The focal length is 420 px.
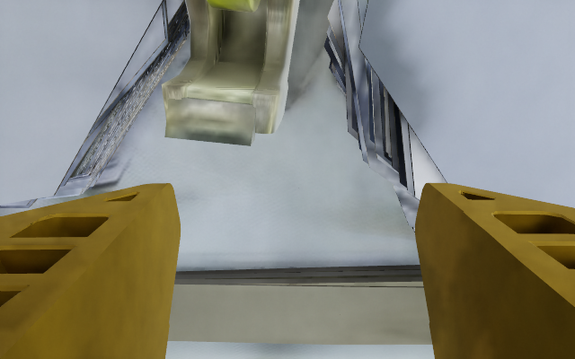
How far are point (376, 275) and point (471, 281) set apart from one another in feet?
0.94

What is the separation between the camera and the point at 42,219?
0.07 m

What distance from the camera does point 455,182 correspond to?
20.2 centimetres

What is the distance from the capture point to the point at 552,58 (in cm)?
18.6

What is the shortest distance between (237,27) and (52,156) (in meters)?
0.15

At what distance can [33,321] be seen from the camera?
0.04 m

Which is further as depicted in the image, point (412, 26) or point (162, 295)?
point (412, 26)

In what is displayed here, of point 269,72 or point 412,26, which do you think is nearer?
point 412,26

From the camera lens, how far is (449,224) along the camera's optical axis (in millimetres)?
75

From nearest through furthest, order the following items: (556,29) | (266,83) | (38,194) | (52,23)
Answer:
(556,29) < (266,83) < (52,23) < (38,194)

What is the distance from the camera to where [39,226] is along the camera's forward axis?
2.58 inches

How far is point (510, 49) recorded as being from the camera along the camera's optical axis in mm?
186

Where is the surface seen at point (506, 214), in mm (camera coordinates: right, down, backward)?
(35, 6, -68)

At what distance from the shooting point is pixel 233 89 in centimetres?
20.8

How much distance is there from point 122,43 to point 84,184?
0.426 feet

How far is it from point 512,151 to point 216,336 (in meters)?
0.26

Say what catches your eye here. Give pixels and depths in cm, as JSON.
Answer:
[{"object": "cardboard strip", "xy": [278, 275], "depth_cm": 34.5}, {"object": "long beige strip", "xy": [228, 317], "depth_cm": 34.1}]

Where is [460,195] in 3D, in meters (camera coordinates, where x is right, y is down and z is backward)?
(0.032, 0.003, -0.077)
